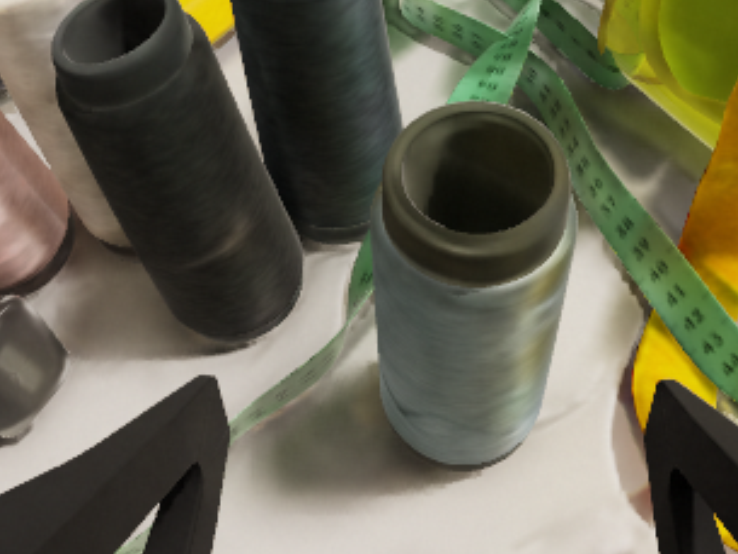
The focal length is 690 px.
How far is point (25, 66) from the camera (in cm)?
15.8
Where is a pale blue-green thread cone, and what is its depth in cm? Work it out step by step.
Location: (448, 327)
Endpoints: (373, 286), (566, 286)
Span in pixels = 566 - 373 = 193 px
True span ≈ 3.6 cm
Distance = focal length · true span / span in pixels = 690 · 3.6 / 193 = 12.9 cm
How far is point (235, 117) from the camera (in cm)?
16.5
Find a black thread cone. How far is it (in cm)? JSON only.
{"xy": [139, 119], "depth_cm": 13.5}
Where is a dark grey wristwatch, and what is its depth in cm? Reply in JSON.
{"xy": [15, 383], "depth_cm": 18.9}
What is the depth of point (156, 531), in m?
0.089
